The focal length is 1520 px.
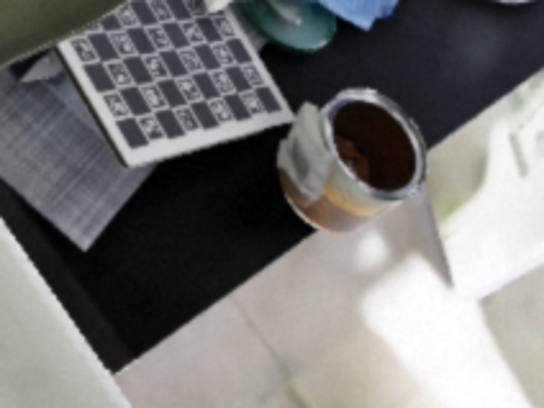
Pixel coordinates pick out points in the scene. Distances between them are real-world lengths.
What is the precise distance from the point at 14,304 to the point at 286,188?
1.210 ft

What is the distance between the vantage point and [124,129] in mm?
925

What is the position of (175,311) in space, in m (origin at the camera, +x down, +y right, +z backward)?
(0.069, -0.061, -0.966)

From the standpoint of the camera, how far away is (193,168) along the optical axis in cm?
102.1

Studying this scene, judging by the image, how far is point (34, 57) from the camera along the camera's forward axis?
0.935 meters

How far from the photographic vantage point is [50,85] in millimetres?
986

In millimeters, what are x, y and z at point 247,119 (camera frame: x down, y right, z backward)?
(-57, -16, -1031)

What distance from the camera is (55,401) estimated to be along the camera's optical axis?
69.9 cm

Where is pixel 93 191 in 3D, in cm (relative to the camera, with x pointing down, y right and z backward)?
(-0.8, -11.3, -96.8)

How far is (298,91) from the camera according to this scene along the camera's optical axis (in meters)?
1.100

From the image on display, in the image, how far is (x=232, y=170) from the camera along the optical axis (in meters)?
1.037

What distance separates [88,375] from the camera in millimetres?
708

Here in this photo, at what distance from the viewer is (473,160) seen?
207.3cm
